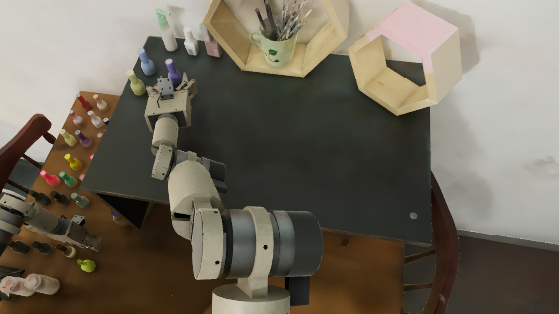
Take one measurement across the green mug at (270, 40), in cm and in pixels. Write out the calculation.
Real size ≈ 10.9 cm
Edges: (250, 31), (292, 51)
Size in pixels = √((292 - 250)² + (51 - 31)²) = 47 px
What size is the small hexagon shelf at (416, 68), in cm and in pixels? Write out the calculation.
Real size ≈ 19.4 cm
Edges: (378, 22), (442, 98)
Size in pixels = √((442 - 378)² + (98 - 22)²) = 99 px
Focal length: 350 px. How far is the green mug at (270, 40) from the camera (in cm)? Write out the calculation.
Depth = focal length × real size / size in pixels = 350 × 10.9 / 47 = 81.2 cm
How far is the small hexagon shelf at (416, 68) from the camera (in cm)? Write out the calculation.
Depth = focal length × real size / size in pixels = 350 × 19.4 / 99 = 68.6 cm
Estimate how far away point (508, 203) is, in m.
1.381
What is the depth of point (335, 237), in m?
0.989
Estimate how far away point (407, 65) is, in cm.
85.8
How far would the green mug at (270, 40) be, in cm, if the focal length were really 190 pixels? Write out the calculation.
Depth = focal length × real size / size in pixels = 190 × 10.9 / 47 = 44.1 cm
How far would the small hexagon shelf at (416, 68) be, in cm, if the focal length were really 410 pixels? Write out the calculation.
Depth = focal length × real size / size in pixels = 410 × 19.4 / 99 = 80.3 cm
